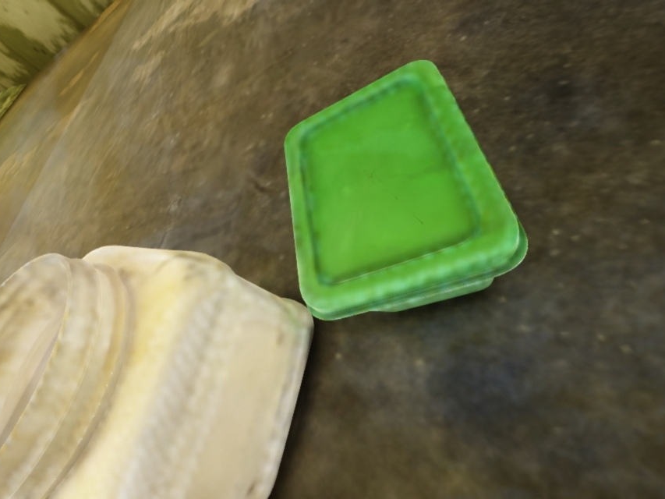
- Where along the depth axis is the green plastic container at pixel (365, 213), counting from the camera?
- ~11.4 centimeters
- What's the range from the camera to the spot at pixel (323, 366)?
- ~16.3 centimeters
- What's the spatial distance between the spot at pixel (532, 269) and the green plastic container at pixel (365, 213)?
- ~9.5 centimeters
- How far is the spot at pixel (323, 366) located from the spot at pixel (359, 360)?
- ~2.3 centimeters
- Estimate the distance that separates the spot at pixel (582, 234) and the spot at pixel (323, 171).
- ~13.2 centimeters
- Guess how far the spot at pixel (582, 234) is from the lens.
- ~14.2 centimeters
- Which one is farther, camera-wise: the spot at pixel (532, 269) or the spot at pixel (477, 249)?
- The spot at pixel (532, 269)
